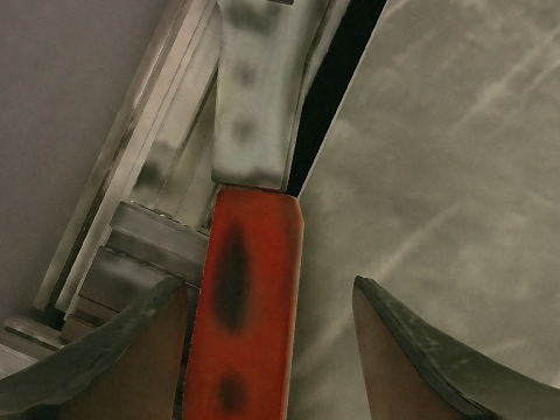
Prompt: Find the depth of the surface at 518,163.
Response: 7.4 inches, roughly.

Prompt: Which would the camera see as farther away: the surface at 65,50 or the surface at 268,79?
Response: My answer is the surface at 268,79.

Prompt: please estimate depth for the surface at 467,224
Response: I'd estimate 7.4 inches.

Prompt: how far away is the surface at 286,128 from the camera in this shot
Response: It's roughly 7.0 inches from the lens.

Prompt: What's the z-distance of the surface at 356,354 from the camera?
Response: The depth is 7.5 inches.

